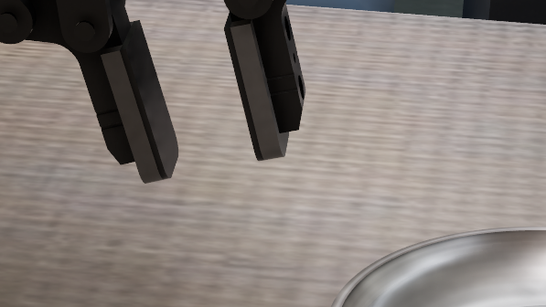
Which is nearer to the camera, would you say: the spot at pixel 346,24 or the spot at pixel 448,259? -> The spot at pixel 448,259
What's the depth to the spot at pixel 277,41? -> 41.2 centimetres
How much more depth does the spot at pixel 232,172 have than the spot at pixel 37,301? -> 8.6 centimetres
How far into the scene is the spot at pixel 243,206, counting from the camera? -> 53.8 centimetres
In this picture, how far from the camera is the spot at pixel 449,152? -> 58.4 centimetres
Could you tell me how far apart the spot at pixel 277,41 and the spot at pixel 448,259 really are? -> 10.8 centimetres
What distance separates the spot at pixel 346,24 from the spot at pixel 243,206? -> 18.4 centimetres
